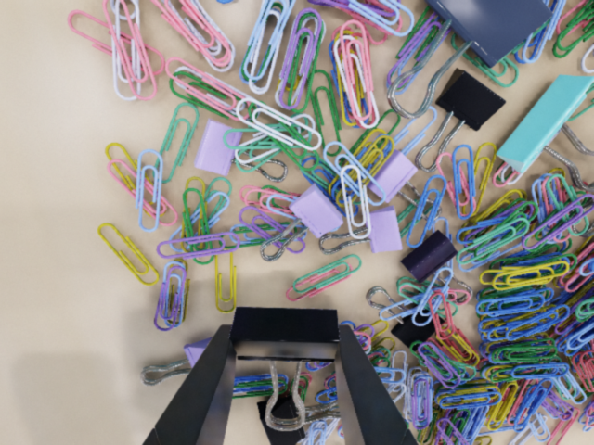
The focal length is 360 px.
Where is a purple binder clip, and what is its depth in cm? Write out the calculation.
Pixel: (390, 173)
Opposite edges: (387, 202), (414, 166)
Apparent size = sqrt((414 - 387)^2 + (202 - 166)^2) = 45 px
Actual size ≈ 1.6 cm
Depth = focal length * actual size / apparent size = 360 * 1.6 / 45 = 12.8 cm
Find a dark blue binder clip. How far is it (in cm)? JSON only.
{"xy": [492, 24], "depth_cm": 10.8}
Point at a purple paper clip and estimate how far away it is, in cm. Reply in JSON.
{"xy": [567, 224], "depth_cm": 13.2}
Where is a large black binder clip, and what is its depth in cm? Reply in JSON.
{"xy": [312, 330], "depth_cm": 10.7}
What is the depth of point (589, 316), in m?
0.153
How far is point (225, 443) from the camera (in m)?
0.169
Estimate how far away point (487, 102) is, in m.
0.121
